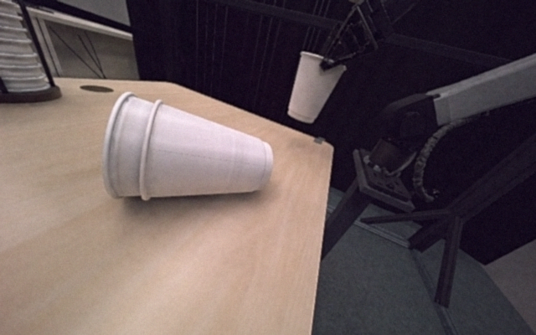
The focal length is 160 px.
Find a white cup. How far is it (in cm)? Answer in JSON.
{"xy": [184, 153], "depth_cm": 12.1}
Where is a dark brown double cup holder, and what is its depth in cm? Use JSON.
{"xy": [50, 93], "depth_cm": 25.0}
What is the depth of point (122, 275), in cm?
10.1
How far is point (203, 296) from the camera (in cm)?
10.2
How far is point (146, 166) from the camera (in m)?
0.111
